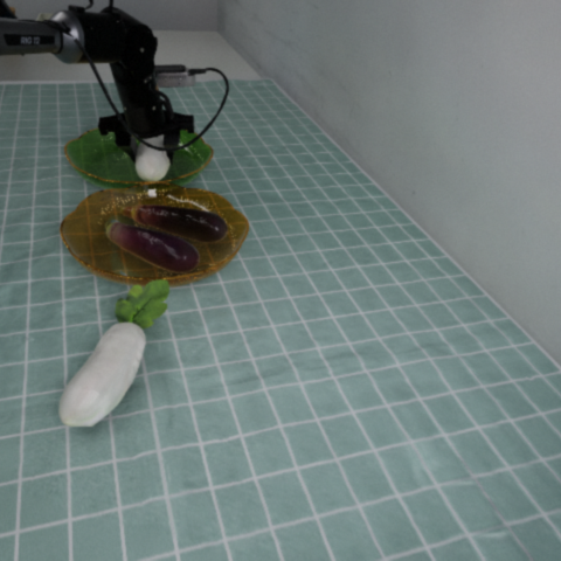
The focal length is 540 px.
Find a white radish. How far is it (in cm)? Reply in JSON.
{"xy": [125, 358], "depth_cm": 51.1}
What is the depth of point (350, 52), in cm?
103.9
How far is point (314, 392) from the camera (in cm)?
56.1
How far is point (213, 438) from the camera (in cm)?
50.5
